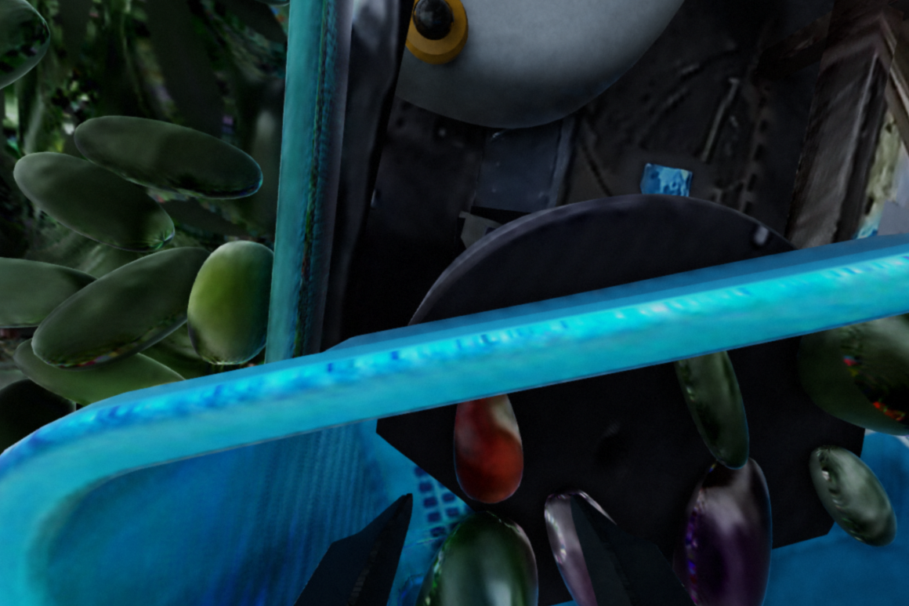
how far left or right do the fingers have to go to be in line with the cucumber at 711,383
The sideways correction needed to align the end effector with the cucumber at 711,383 is 108 millimeters to the right.
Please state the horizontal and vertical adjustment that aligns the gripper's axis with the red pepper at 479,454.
To point right at the red pepper at 479,454, I need to shift 6 millimeters to the left and 2 millimeters up.
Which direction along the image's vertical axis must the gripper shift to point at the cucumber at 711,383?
In the wrist camera frame, the gripper points at the cucumber at 711,383 by going up.
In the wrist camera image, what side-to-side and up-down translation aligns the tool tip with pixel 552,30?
In the plane normal to the approach direction, the tool must move to align with pixel 552,30 by 66 millimeters to the right and 360 millimeters up.
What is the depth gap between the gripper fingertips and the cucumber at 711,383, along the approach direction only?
The cucumber at 711,383 lies ahead of the gripper tips, along the gripper axis, by 40 millimeters.
